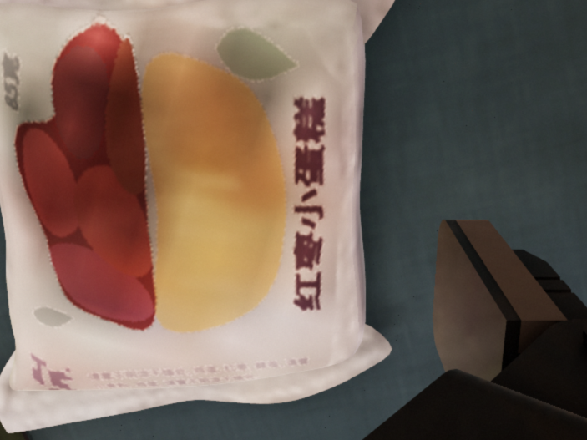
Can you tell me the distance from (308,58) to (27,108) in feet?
0.188

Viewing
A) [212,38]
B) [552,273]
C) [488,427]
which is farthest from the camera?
[212,38]

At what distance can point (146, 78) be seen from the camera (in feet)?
0.459

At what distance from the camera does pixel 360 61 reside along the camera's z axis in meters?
0.144

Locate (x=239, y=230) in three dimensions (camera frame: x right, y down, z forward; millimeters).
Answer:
(-11, 2, 148)

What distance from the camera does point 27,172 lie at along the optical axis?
14.5 cm

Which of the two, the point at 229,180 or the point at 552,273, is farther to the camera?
the point at 229,180

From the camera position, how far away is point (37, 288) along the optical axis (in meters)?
0.153

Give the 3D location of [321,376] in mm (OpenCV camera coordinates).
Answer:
(7, 38, 172)

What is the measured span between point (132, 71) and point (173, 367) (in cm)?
6.6

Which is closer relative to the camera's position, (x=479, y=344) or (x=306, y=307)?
(x=479, y=344)

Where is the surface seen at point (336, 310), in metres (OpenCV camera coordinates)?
(0.010, 0.020, 0.157)

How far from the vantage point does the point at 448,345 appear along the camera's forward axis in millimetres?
104

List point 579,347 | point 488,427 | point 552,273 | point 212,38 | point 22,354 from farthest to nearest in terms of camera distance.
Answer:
point 22,354, point 212,38, point 552,273, point 579,347, point 488,427

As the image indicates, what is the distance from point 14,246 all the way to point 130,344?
0.033 metres

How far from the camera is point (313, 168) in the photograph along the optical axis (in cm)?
14.5

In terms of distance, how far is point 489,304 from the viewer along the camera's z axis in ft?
0.268

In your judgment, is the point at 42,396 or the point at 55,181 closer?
the point at 55,181

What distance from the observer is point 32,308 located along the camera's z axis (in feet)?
0.508

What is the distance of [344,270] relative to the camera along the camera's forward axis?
155 millimetres

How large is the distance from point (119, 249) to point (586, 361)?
0.105 meters

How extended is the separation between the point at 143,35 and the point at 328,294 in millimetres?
67

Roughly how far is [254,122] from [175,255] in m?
0.033
